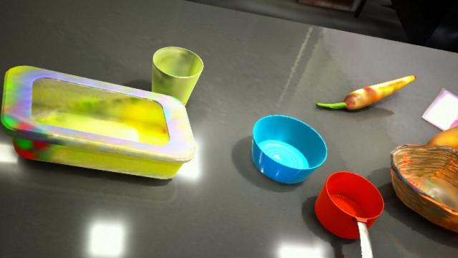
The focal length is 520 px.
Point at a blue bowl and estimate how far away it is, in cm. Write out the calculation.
Location: (279, 157)
Opposite edges: (258, 121), (311, 174)
Size in the image = √((311 - 258)² + (174 - 121)²) = 75 px
Real size ≈ 11.9 cm
Distance = focal length · real size / size in the image = 520 · 11.9 / 75 = 82.5 cm
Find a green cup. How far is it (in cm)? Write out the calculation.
Location: (172, 80)
Opposite edges: (152, 63), (196, 82)
Size in the image = √((196 - 152)² + (82 - 63)²) = 48 px
Real size ≈ 7.4 cm
Distance = focal length · real size / size in the image = 520 · 7.4 / 48 = 80.2 cm
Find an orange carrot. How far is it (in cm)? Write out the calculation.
Location: (357, 97)
Opposite edges: (365, 87), (370, 104)
Size in the image = √((370 - 365)² + (104 - 87)²) = 18 px
Real size ≈ 3.3 cm
Distance = focal length · real size / size in the image = 520 · 3.3 / 18 = 95.3 cm
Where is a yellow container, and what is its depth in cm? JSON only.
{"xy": [65, 117], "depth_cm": 75.9}
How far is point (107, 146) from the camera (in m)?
0.67
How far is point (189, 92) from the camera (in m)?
0.83
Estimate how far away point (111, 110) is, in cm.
77.9
